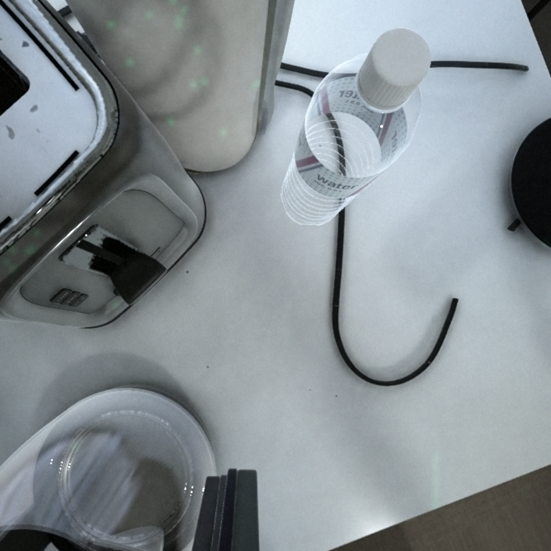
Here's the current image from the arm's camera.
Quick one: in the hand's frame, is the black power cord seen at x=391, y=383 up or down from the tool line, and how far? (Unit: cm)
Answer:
5.0 cm down.
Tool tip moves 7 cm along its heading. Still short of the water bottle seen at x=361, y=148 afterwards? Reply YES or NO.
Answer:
YES.
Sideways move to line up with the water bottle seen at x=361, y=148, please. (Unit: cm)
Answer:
6.3 cm right.
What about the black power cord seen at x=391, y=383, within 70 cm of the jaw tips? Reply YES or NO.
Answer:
YES.
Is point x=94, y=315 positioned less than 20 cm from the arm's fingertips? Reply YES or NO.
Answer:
NO.
